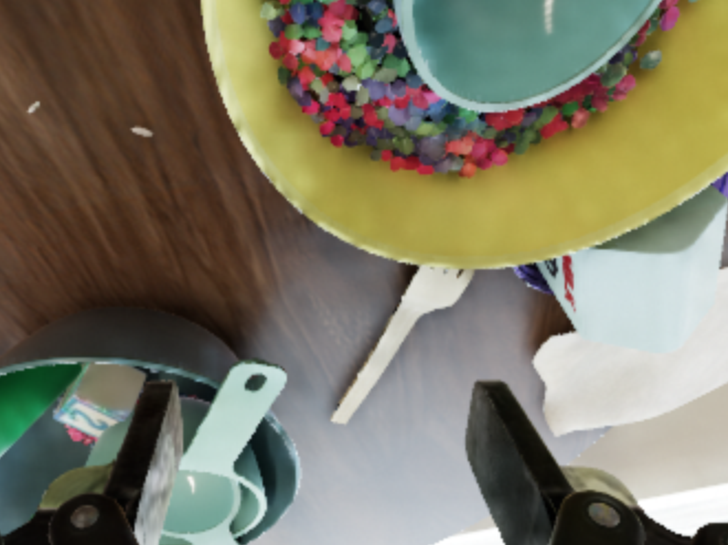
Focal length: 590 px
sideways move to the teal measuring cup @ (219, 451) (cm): 3.7 left
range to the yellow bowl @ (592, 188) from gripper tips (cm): 12.8
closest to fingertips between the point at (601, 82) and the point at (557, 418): point at (601, 82)
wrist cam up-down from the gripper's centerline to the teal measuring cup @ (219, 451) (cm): 8.5 down
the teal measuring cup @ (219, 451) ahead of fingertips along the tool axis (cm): 7.7
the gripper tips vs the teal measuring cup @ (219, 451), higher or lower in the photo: higher
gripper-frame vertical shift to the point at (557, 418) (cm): 13.7 down
